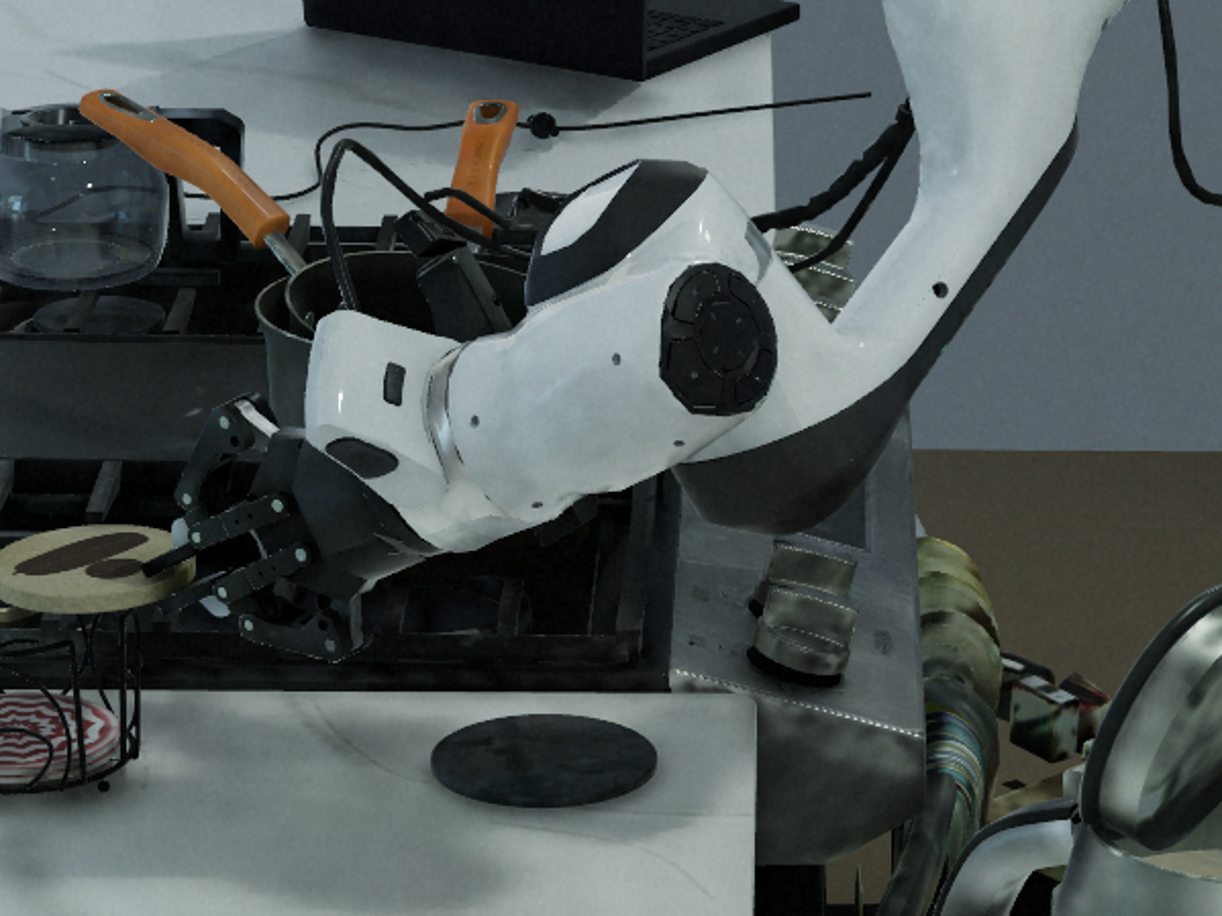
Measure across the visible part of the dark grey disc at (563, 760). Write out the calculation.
Physical span ≈ 11.0 cm
Edge pixels: (430, 760), (656, 760)
Apparent span = 656 − 430 = 226 px
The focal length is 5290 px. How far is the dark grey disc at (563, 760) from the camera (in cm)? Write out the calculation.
Distance = focal length × physical span / apparent span = 5290 × 11.0 / 226 = 257.5 cm
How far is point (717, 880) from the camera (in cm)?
246.6
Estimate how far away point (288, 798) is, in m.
2.57
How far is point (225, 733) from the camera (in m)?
2.65
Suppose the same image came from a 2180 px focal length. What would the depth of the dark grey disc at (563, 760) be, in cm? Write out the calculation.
Distance = focal length × physical span / apparent span = 2180 × 11.0 / 226 = 106.1 cm
